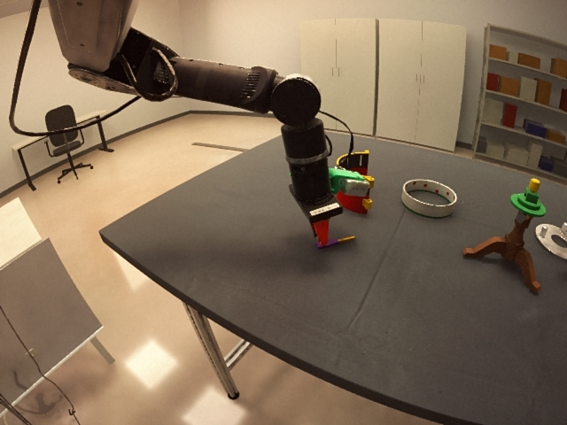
Of the two, the green stepped disc at (520, 202) and the carrier disc at (551, 230), which one is farther back? Answer: the carrier disc
Estimate depth: the white ring band at (426, 208). Answer: roughly 54.7 centimetres
What's farther from the viewpoint: the brown wooden support at (523, 256) or the surface at (75, 314)? Answer: the surface at (75, 314)
What distance is there between the green stepped disc at (520, 202) and the brown wooden support at (523, 256)? Answer: roughly 9.6 centimetres
